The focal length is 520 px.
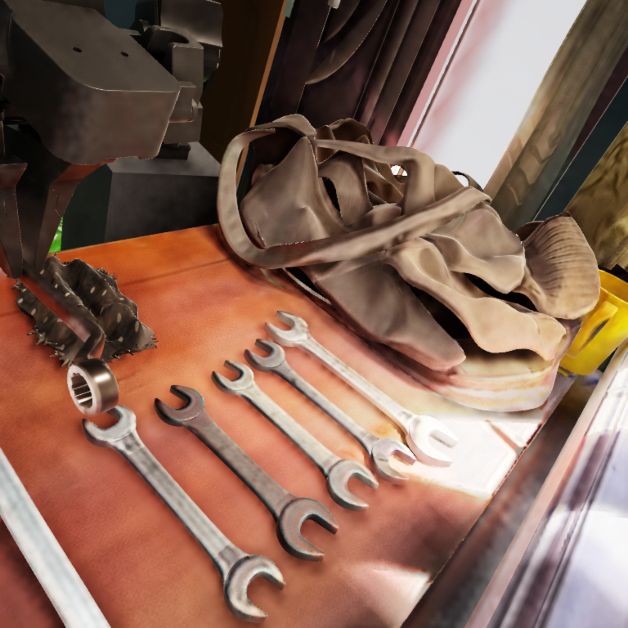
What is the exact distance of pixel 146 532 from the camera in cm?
24.5

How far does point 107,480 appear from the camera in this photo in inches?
10.19

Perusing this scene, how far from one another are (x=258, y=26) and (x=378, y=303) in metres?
1.661

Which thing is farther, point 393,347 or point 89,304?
point 393,347

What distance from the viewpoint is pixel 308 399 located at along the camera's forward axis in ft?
1.145

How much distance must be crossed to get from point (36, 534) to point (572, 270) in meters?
0.409

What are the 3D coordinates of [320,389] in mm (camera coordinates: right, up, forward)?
(4, -53, 364)

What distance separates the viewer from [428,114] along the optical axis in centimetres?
149.3

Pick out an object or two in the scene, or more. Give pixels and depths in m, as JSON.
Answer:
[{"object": "long offset ring wrench", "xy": [78, 609], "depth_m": 0.199}, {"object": "dark open end wrench", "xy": [288, 531], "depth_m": 0.263}, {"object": "shiny open end wrench", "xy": [186, 510], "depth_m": 0.255}, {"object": "slim open end wrench", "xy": [374, 446], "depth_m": 0.330}, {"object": "brown canvas bag", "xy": [330, 220], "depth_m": 0.480}, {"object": "dark offset ring wrench", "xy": [84, 374], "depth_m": 0.219}]

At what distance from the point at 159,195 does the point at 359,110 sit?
0.913m

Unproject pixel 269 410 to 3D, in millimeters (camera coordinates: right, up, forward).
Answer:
(-28, -60, 326)

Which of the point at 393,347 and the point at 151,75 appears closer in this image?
the point at 151,75

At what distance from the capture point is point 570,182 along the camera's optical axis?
131.1 cm

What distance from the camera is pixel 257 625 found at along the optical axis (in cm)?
22.9

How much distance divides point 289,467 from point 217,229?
268 mm

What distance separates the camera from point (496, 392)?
403mm

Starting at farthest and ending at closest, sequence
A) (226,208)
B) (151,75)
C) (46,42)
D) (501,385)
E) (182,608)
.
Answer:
(226,208) → (501,385) → (182,608) → (151,75) → (46,42)

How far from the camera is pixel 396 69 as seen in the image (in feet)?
4.408
